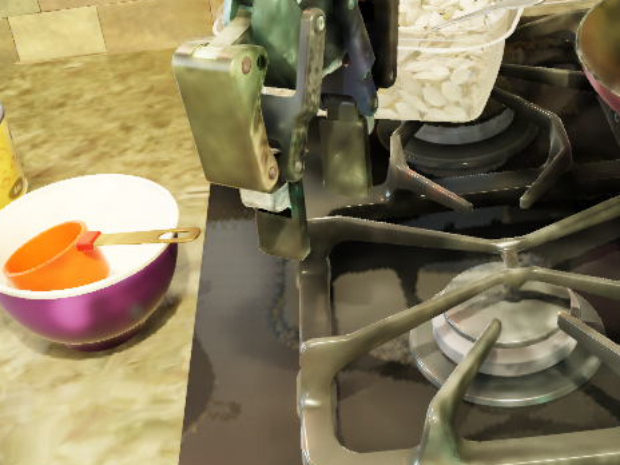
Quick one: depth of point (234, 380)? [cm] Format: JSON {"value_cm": 59.6}
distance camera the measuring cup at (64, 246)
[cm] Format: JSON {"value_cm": 65.7}
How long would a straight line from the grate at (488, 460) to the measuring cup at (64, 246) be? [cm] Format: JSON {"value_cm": 29.2}
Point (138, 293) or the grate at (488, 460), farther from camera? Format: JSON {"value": "point (138, 293)"}
